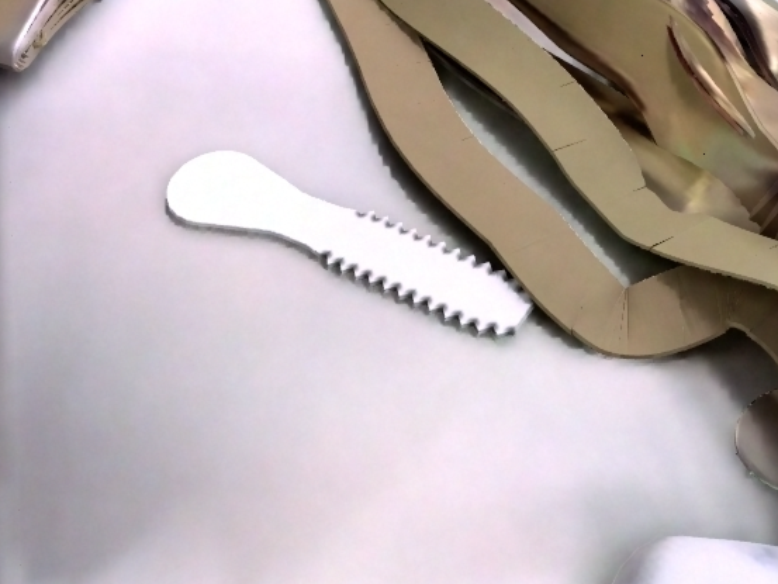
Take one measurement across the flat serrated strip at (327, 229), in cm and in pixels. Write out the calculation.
True size: about 17.6 cm
Edge pixels: (175, 172), (530, 306)
Size in pixels = sqrt((530 - 175)^2 + (306 - 172)^2) = 379 px
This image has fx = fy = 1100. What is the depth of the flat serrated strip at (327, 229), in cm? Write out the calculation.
Distance = focal length * true size / size in pixels = 1100 * 17.6 / 379 = 51.1 cm
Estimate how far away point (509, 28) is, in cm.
55.4
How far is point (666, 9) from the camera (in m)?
0.512
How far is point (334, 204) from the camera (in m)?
0.494
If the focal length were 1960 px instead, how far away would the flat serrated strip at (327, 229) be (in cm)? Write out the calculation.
Distance = focal length * true size / size in pixels = 1960 * 17.6 / 379 = 91.0 cm
